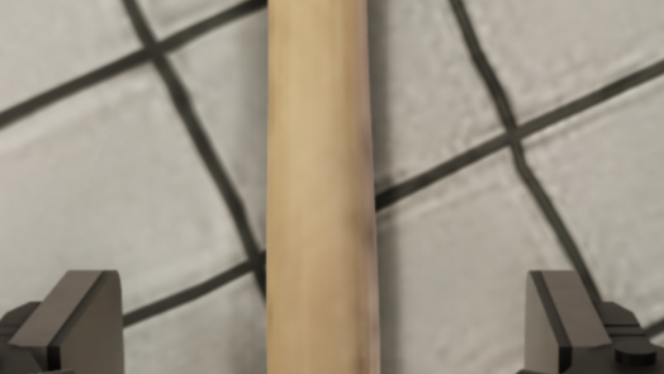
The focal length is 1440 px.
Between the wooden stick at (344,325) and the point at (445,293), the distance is 24 mm.
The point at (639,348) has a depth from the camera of 164 mm.
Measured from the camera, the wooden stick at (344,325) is 225 mm away.
